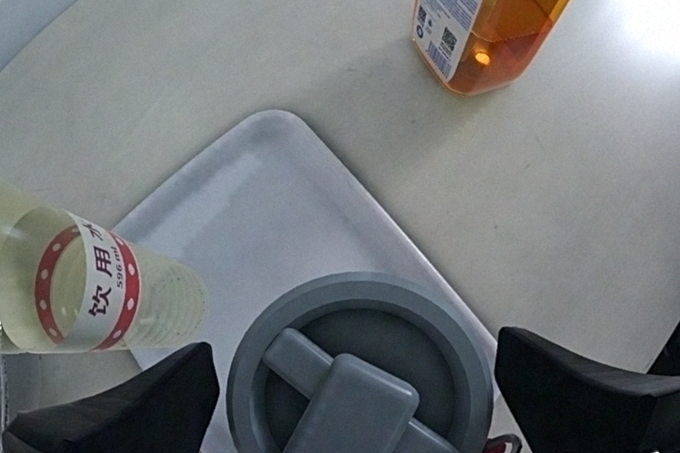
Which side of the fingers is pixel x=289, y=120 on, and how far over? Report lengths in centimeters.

4.6 cm to the left

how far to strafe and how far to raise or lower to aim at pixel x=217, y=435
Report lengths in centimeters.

9.3 cm to the left, then 10.8 cm down

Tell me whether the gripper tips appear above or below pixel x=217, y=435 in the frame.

above

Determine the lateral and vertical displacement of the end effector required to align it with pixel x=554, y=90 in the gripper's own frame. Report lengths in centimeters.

17.4 cm to the right, then 12.5 cm up

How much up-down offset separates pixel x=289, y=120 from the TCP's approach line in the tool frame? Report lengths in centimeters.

8.7 cm up

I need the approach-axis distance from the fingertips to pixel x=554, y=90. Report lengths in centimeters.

approximately 20.4 cm

